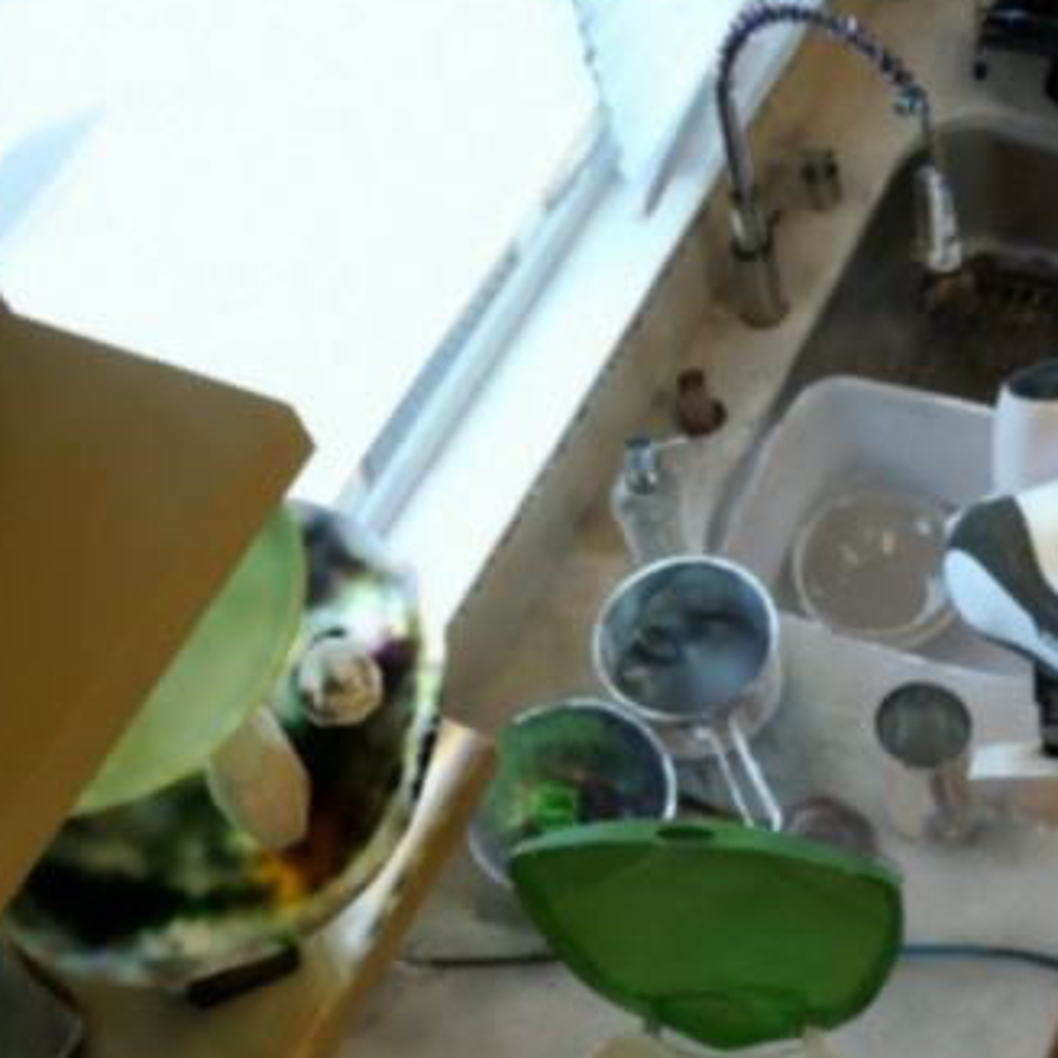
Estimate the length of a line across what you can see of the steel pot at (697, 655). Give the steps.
Real size ≈ 16.1 cm
Edges: (611, 694), (778, 694)
Size in pixels = 778 − 611 = 167 px
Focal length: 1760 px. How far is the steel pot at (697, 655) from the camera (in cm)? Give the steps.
Distance from the camera = focal length × real size ÷ size in pixels = 1760 × 16.1 ÷ 167 = 169.7 cm
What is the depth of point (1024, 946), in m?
1.502
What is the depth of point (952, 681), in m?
1.655
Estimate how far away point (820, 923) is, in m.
1.211
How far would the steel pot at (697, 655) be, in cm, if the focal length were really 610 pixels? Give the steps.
Distance from the camera = focal length × real size ÷ size in pixels = 610 × 16.1 ÷ 167 = 58.8 cm
